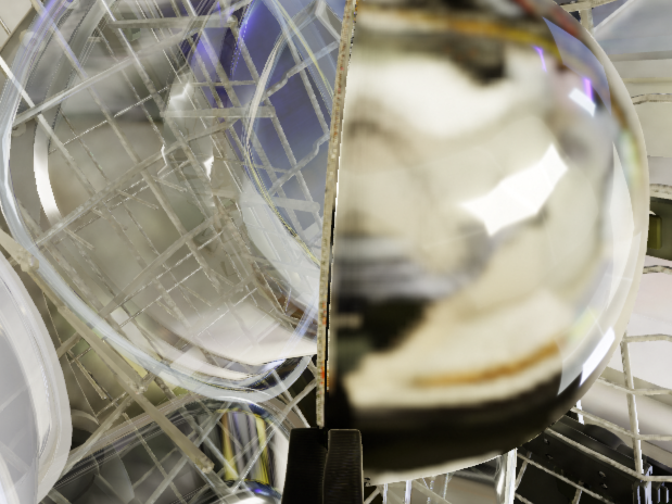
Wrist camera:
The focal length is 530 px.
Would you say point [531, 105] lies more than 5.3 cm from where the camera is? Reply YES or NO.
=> YES
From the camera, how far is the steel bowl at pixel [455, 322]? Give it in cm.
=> 11.0
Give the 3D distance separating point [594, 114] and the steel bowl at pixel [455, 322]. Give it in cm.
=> 5.7
